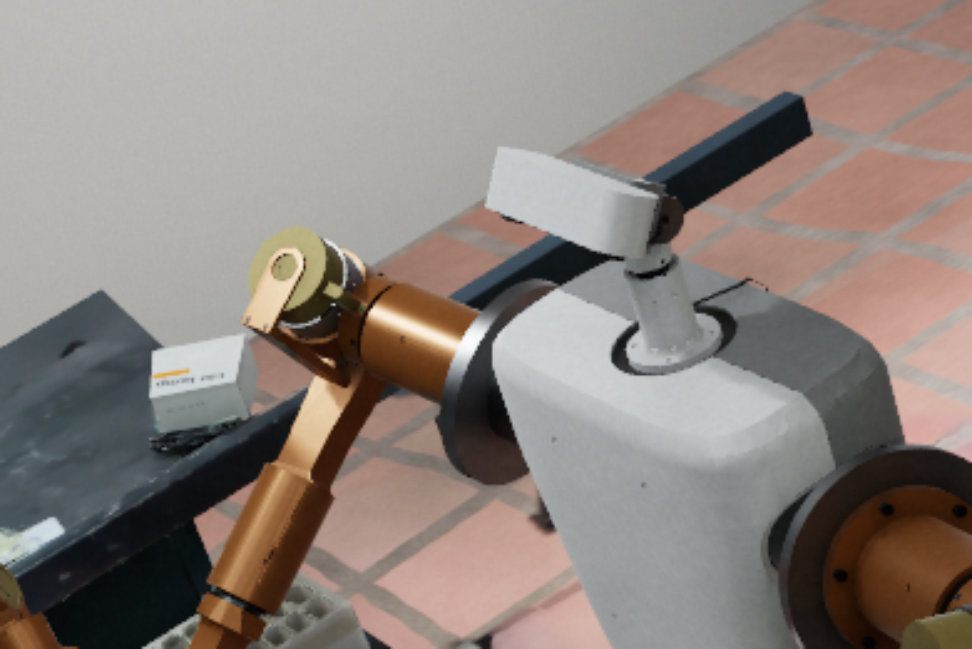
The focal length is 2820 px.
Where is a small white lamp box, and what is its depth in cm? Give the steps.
Position in the image: (210, 381)
Opposite edges: (149, 393), (258, 373)
Apparent size = √((258 - 149)² + (393 - 373)²) = 111 px
Actual size ≈ 10.9 cm
Distance from the camera = focal length · actual size / apparent size = 2820 · 10.9 / 111 = 276.9 cm
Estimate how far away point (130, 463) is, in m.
2.671
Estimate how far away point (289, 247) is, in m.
2.286
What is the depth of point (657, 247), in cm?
193.9
